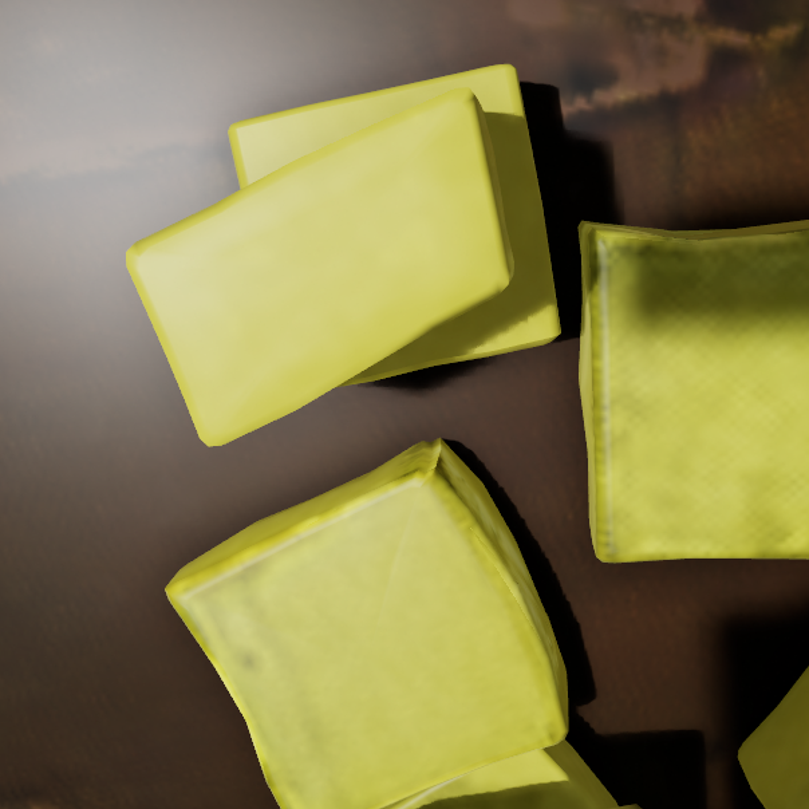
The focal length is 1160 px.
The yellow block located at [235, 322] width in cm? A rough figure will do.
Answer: 2 cm
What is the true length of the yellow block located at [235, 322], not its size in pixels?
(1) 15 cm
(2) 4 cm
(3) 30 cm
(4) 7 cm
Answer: (2) 4 cm
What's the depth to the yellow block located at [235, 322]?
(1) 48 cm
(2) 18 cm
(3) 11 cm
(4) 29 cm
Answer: (3) 11 cm
